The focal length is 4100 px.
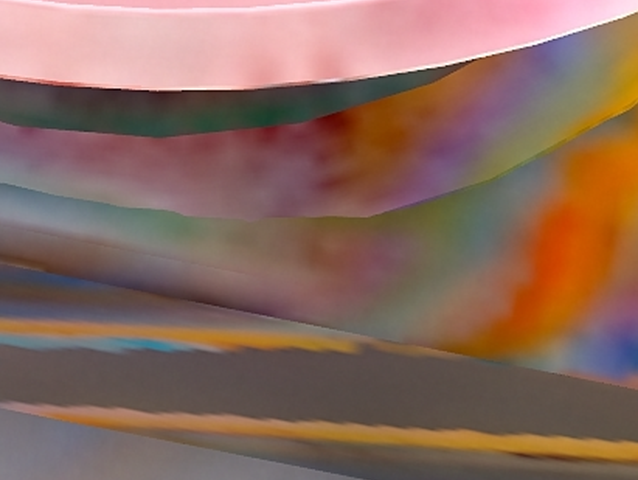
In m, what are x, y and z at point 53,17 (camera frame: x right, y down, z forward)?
(-0.029, -0.024, 0.448)

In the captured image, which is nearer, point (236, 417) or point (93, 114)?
point (93, 114)

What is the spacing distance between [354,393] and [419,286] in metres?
0.035

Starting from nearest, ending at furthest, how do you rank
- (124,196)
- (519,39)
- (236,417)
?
1. (519,39)
2. (124,196)
3. (236,417)

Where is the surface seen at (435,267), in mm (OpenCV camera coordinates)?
(16, 4, 554)

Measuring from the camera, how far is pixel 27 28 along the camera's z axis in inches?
17.59

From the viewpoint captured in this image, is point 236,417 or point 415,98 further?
point 236,417

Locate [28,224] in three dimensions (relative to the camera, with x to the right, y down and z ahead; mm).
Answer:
(-39, -2, 551)

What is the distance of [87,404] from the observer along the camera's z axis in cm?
61.6

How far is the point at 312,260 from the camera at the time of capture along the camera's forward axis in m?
0.554

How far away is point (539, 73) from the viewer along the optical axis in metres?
0.570

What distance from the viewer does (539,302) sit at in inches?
21.77

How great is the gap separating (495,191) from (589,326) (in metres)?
0.024

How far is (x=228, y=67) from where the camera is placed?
17.61 inches

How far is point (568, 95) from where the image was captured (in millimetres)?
567

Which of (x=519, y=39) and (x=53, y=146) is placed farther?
(x=53, y=146)

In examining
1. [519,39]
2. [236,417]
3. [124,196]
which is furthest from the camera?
[236,417]

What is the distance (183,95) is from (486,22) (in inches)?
4.93

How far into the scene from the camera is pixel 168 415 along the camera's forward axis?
24.14 inches

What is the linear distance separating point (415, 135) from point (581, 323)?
3.6 cm

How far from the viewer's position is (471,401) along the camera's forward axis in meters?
0.575

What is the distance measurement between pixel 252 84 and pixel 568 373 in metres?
0.118

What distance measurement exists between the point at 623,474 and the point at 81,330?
3.28 inches
